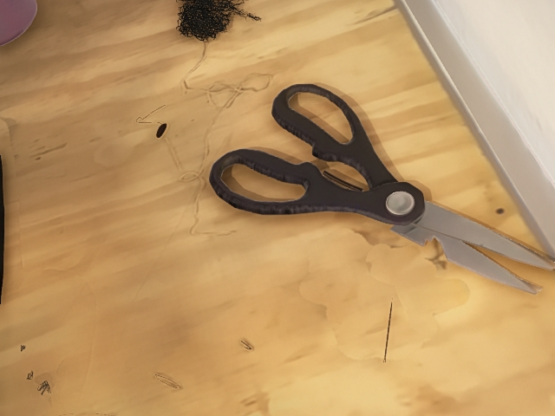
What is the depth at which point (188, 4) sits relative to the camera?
59.2 centimetres

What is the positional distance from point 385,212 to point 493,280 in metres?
0.072

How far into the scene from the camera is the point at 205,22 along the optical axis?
0.579 meters

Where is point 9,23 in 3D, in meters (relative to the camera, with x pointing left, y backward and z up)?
(0.202, -0.607, 0.139)

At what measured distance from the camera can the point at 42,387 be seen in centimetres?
43.9

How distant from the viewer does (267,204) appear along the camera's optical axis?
476 millimetres

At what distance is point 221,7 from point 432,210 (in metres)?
0.241

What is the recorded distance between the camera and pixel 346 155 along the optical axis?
0.488 meters

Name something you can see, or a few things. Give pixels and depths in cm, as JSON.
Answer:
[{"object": "black handled scissors", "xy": [423, 220], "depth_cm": 45.6}]

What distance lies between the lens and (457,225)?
45.0 centimetres

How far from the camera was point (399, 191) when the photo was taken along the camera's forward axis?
0.467 meters

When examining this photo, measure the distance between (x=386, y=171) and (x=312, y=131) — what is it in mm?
56

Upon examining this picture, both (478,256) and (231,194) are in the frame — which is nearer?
(478,256)

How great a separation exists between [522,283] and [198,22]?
299mm

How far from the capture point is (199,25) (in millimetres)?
579

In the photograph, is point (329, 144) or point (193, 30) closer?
point (329, 144)

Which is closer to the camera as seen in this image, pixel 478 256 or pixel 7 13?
pixel 478 256

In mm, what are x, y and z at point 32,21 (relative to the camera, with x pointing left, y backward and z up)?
(191, -626, 146)
